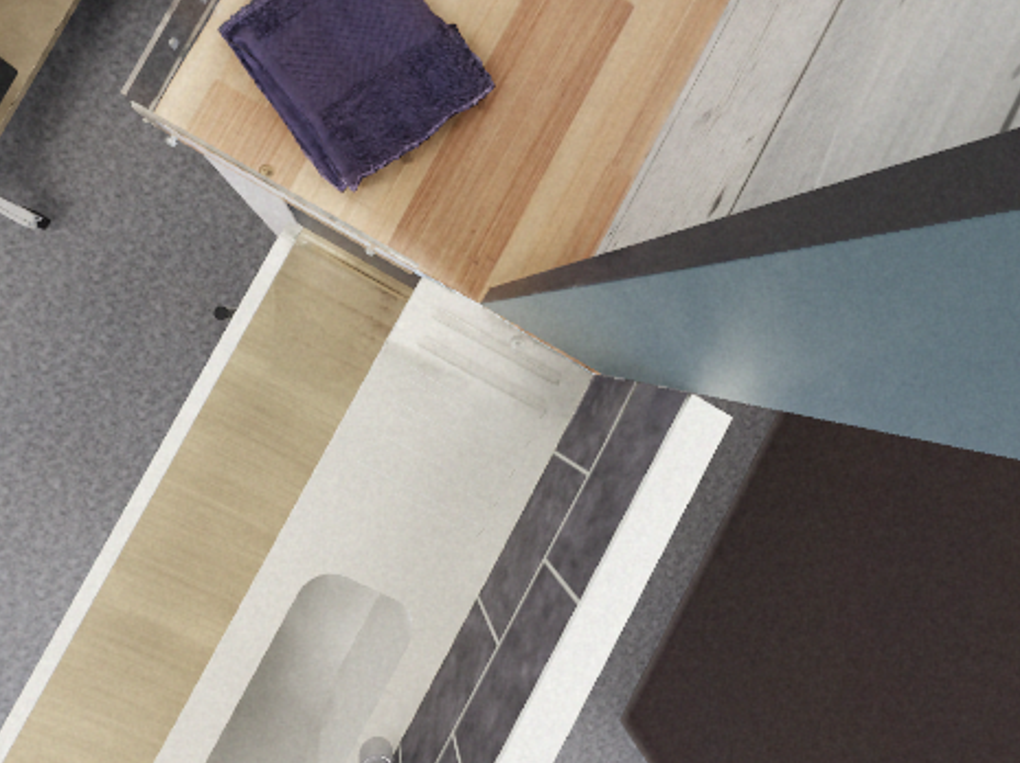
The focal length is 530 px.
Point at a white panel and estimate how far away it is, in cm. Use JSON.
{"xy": [205, 386], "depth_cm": 40.1}
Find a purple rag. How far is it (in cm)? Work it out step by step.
Position in the image: (314, 51)
Edge pixels: (276, 113), (427, 5)
Apparent size = sqrt((427 - 276)^2 + (113 - 5)^2) = 186 px
Actual size: about 10.2 cm
Distance from the camera = focal length * actual size / apparent size = 530 * 10.2 / 186 = 29.1 cm
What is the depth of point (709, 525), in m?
1.008
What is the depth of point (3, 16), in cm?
72.0
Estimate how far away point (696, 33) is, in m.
0.326
